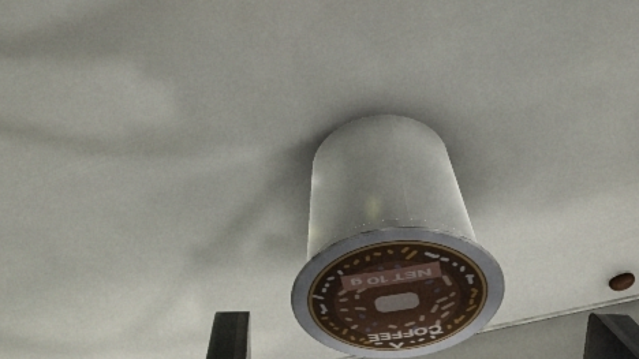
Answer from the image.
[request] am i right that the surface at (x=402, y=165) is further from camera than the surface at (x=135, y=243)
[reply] no
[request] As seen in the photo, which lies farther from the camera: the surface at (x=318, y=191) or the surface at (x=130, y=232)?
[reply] the surface at (x=130, y=232)
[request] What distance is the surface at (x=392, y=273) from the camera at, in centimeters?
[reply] 17.1 centimetres
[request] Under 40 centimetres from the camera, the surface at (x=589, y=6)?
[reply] yes
